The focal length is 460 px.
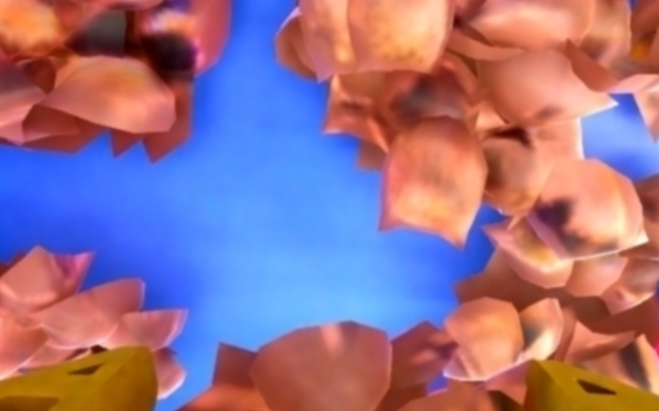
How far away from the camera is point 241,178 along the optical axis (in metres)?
0.155

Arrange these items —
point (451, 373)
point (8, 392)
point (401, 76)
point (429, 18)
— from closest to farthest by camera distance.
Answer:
point (8, 392)
point (429, 18)
point (401, 76)
point (451, 373)

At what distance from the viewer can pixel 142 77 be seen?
0.117 m

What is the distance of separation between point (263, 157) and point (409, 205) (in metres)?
0.059

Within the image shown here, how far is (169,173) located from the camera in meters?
0.153

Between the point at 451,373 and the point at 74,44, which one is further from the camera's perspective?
the point at 451,373

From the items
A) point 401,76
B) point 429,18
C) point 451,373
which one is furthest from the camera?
point 451,373

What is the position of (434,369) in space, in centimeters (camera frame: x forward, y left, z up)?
(11.0, -2.4, -3.8)

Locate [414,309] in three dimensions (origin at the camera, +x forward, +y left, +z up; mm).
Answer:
(182, -33, -40)

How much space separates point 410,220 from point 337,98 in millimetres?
39

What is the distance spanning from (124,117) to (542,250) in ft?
0.426

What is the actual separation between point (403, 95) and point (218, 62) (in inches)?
2.29

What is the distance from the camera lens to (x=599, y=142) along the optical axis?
0.151 metres

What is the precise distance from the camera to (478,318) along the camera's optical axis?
0.139 m

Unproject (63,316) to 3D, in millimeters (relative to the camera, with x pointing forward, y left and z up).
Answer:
(136, 79, -33)

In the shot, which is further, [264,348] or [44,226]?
[44,226]

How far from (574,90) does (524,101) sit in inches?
0.45

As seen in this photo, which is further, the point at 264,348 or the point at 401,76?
the point at 401,76

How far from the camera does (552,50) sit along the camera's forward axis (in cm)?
10.9

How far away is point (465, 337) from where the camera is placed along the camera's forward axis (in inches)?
5.51

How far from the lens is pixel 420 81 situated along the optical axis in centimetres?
11.6

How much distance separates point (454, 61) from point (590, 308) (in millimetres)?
107

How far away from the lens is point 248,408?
91mm
